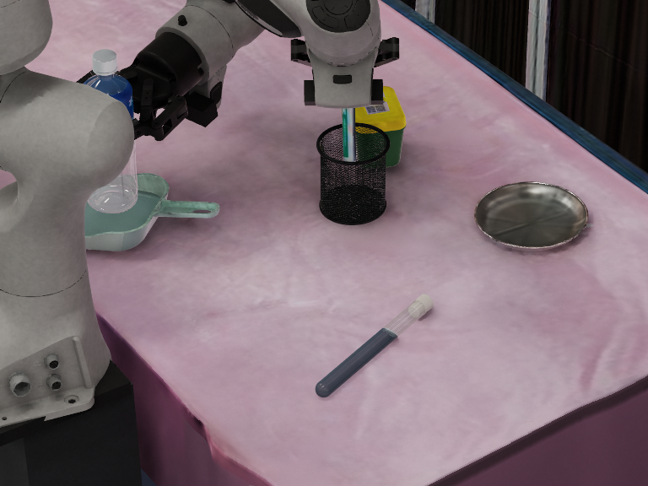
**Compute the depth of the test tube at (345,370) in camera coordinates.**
9.3 ft

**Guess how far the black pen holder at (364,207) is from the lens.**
10.1 ft

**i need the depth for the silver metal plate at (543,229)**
10.1 ft

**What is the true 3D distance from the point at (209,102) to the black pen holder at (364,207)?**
0.8 ft

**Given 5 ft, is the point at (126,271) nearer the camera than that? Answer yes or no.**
No

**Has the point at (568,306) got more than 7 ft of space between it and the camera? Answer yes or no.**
Yes

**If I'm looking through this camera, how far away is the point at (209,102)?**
10.2 ft

